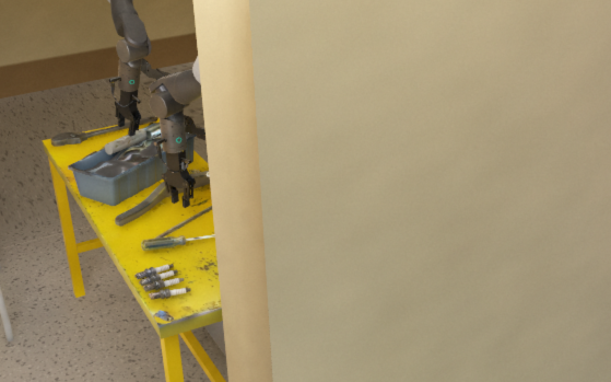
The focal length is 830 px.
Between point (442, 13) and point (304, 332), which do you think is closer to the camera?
point (442, 13)

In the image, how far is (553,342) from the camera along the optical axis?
1829 millimetres

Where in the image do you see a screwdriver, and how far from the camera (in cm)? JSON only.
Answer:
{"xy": [162, 244], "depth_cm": 192.9}

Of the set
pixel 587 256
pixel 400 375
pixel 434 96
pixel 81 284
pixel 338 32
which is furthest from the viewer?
pixel 81 284

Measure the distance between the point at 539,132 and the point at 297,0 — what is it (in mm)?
587

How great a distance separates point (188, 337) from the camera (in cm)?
225.8

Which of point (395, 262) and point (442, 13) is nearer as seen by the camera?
point (442, 13)

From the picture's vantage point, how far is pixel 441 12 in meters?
1.34

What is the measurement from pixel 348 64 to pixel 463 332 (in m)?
0.67

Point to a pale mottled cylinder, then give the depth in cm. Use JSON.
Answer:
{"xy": [137, 138], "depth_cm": 231.9}

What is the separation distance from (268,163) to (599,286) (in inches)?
35.99

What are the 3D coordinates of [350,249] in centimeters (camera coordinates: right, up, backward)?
(7.8, -10.1, -144.9)

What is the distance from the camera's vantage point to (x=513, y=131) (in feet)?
4.98

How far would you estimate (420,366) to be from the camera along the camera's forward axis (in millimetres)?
1656

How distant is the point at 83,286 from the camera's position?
2.78m

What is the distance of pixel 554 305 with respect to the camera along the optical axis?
1.78 m

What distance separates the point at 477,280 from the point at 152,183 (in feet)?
3.26

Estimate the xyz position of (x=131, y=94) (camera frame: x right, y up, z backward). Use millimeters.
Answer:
(-461, 255, -2195)

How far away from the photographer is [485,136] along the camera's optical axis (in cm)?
149.2
